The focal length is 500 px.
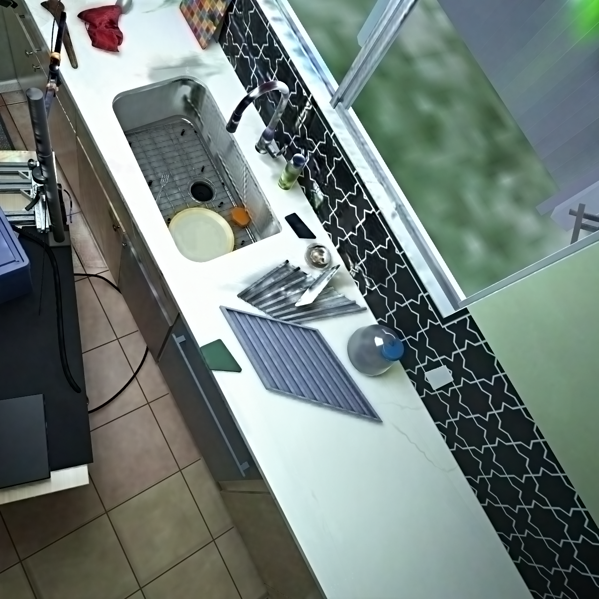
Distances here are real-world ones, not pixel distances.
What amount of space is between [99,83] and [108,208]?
45.9 cm

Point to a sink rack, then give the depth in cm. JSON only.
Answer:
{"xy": [221, 204], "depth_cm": 207.2}

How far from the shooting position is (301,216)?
1933 millimetres

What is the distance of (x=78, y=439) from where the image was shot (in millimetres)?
1566

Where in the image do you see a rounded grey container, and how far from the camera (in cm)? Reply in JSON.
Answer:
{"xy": [369, 357], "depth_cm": 171.5}

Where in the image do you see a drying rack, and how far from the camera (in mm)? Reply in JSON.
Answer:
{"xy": [305, 298], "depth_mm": 1754}

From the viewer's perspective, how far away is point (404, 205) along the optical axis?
5.375 feet

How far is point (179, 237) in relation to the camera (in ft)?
6.394

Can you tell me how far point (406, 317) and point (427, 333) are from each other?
0.311 feet

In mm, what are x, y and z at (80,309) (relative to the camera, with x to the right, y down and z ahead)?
(-1062, 47, 2409)

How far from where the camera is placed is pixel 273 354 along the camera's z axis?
66.79 inches

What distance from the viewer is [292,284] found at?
5.905 ft

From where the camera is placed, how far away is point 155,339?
7.162 feet

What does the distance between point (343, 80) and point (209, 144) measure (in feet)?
2.440

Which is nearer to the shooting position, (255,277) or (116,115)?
(255,277)

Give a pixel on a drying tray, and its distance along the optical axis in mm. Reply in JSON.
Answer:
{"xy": [308, 373], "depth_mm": 1719}

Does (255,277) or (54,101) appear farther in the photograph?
(54,101)

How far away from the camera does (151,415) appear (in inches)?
92.99

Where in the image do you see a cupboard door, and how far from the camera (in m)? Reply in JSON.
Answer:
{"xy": [141, 297], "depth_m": 2.106}

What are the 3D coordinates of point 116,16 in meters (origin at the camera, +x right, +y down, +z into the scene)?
(-0.705, -1.089, 1.911)

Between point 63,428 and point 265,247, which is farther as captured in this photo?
point 265,247

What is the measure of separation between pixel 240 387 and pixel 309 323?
348mm

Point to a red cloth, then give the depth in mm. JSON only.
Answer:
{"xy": [110, 18], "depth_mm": 1888}
